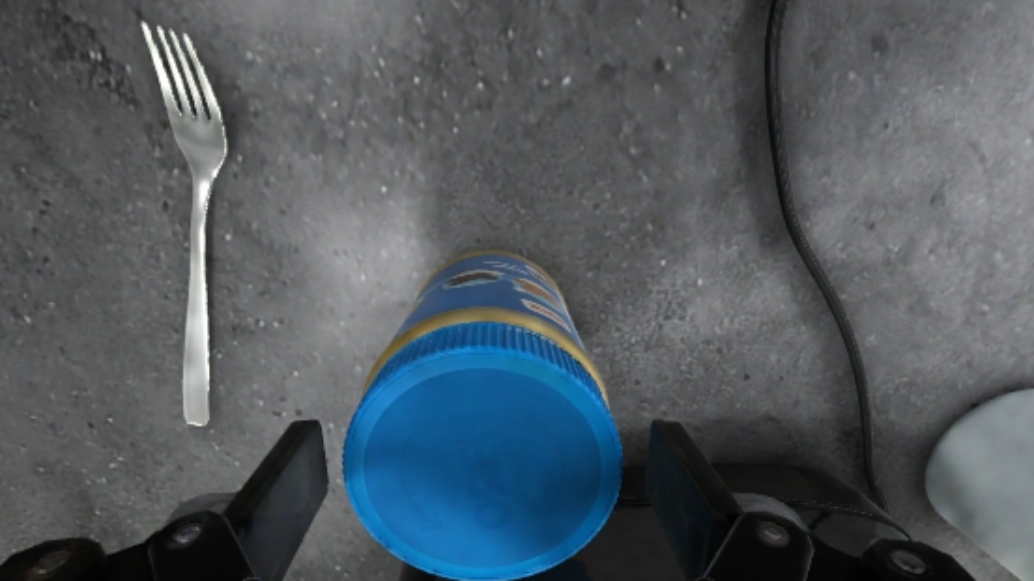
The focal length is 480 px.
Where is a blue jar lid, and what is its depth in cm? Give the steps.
Pixel: (520, 484)
Opposite edges: (387, 360), (577, 551)
Apparent span = √((577 − 387)² + (551 − 360)²) = 269 px
Real span ≈ 7.3 cm
Distance from the camera = focal length × real span ÷ apparent span = 480 × 7.3 ÷ 269 = 13.0 cm
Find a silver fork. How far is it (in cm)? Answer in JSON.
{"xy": [208, 159], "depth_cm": 20.9}
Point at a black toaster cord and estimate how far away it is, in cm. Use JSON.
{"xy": [776, 120], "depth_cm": 19.7}
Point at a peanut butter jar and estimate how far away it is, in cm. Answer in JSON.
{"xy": [515, 281], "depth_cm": 17.1}
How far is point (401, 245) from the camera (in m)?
0.225
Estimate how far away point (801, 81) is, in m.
0.201
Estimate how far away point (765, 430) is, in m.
0.261
